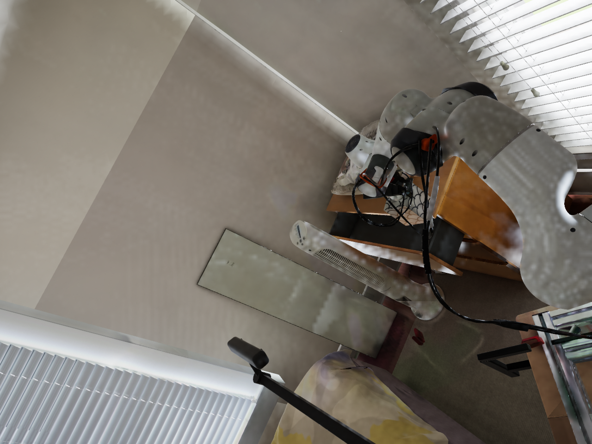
### Give the depth of the long rectangular board at column 358, row 323 relative to the camera.
226 cm

### How far back from the lens is the blind slat at column 534, row 46?
96 cm

### How far is the long rectangular board at column 358, row 323 to the white tower fan at column 399, row 291?
41 cm

### How far off is the white tower fan at column 399, row 291 from whoever took this picture?
201 cm

### From the camera's point of view, which is nearer: the spot at column 97, row 223 or the spot at column 308, row 133?
the spot at column 97, row 223

